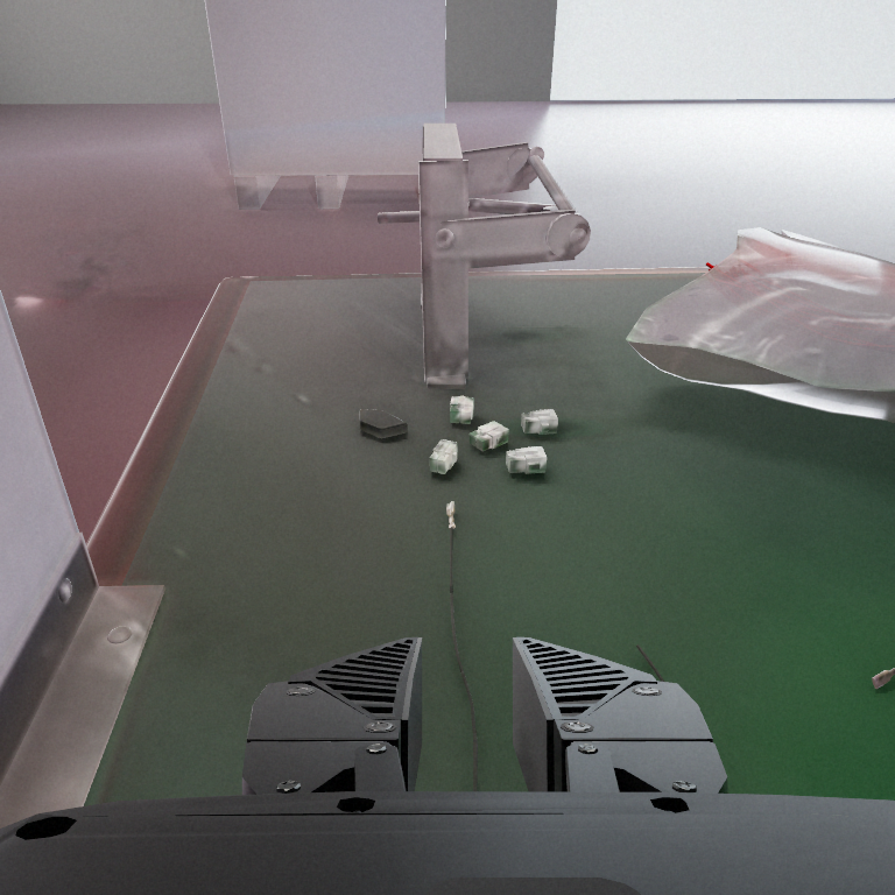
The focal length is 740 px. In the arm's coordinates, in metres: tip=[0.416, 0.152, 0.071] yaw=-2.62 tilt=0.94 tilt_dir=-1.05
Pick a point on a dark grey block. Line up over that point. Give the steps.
Dark grey block: at (378, 421)
Where the gripper would land: (463, 827)
Gap right in the picture ≈ -0.045 m
Gap up in the picture ≈ 0.227 m
Picture right, in the arm's axes = (cos(yaw), sin(yaw)) = (cos(-2.62), sin(-2.62)) = (-0.867, -0.498)
Picture up, in the arm's axes = (-sin(yaw), cos(yaw)) = (0.498, -0.867)
Move = gap right × picture right + gap up × picture up = -0.045 × (-0.867, -0.498) + 0.227 × (0.498, -0.867) = (0.152, -0.174) m
New position = tip + move = (0.416, 0.152) + (0.152, -0.174) = (0.568, -0.022) m
Length of the move = √(0.152² + (-0.174)²) = 0.231 m
Lined up before moving (within 0.02 m)? 0.231 ≥ 0.02, so no
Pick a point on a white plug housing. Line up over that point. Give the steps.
White plug housing: at (518, 463)
Where the gripper would land: (463, 827)
Gap right in the picture ≈ 0.030 m
Gap up in the picture ≈ 0.186 m
Picture right, in the arm's axes = (cos(yaw), sin(yaw)) = (cos(-2.62), sin(-2.62)) = (-0.867, -0.498)
Picture up, in the arm's axes = (-sin(yaw), cos(yaw)) = (0.498, -0.867)
Move = gap right × picture right + gap up × picture up = 0.030 × (-0.867, -0.498) + 0.186 × (0.498, -0.867) = (0.067, -0.176) m
New position = tip + move = (0.416, 0.152) + (0.067, -0.176) = (0.483, -0.024) m
Length of the move = √(0.067² + (-0.176)²) = 0.188 m
Lined up before moving (within 0.02 m)? 0.188 ≥ 0.02, so no
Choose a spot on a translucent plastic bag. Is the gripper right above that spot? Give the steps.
Translucent plastic bag: at (795, 295)
Where the gripper would land: (463, 827)
Gap right in the picture ≈ 0.182 m
Gap up in the picture ≈ 0.256 m
Picture right, in the arm's axes = (cos(yaw), sin(yaw)) = (cos(-2.62), sin(-2.62)) = (-0.867, -0.498)
Picture up, in the arm's axes = (-sin(yaw), cos(yaw)) = (0.498, -0.867)
Move = gap right × picture right + gap up × picture up = 0.182 × (-0.867, -0.498) + 0.256 × (0.498, -0.867) = (-0.030, -0.313) m
New position = tip + move = (0.416, 0.152) + (-0.030, -0.313) = (0.386, -0.161) m
Length of the move = √((-0.030)² + (-0.313)²) = 0.314 m
Lined up (within 0.02 m)? 0.314 ≥ 0.02, so no
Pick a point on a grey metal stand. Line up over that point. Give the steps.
Grey metal stand: at (438, 189)
Where the gripper would land: (463, 827)
Gap right in the picture ≈ -0.012 m
Gap up in the picture ≈ 0.301 m
Picture right, in the arm's axes = (cos(yaw), sin(yaw)) = (cos(-2.62), sin(-2.62)) = (-0.867, -0.498)
Picture up, in the arm's axes = (-sin(yaw), cos(yaw)) = (0.498, -0.867)
Move = gap right × picture right + gap up × picture up = -0.012 × (-0.867, -0.498) + 0.301 × (0.498, -0.867) = (0.160, -0.255) m
New position = tip + move = (0.416, 0.152) + (0.160, -0.255) = (0.576, -0.103) m
Length of the move = √(0.160² + (-0.255)²) = 0.301 m
Lined up before moving (within 0.02 m)? 0.301 ≥ 0.02, so no
